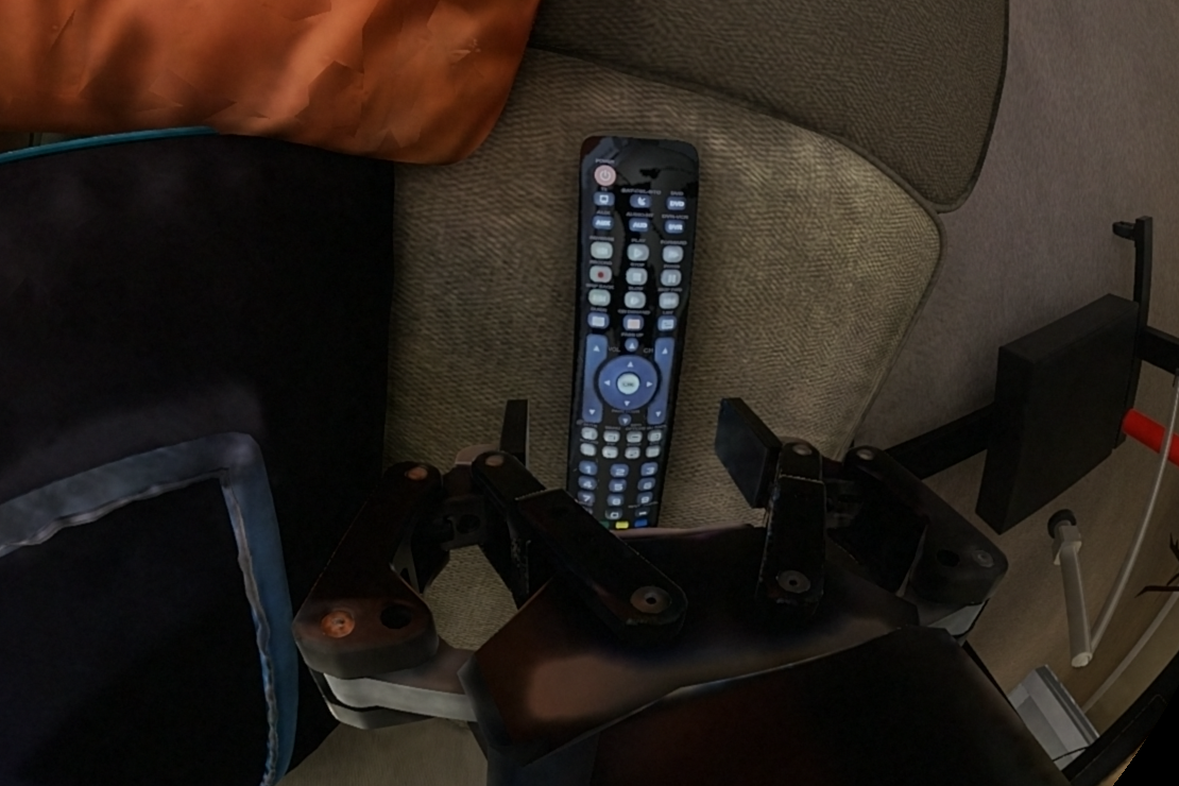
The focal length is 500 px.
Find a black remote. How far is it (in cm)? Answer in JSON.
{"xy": [653, 268], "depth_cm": 19.2}
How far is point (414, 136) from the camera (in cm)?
17.6
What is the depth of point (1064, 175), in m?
0.582
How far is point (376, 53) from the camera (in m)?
0.142
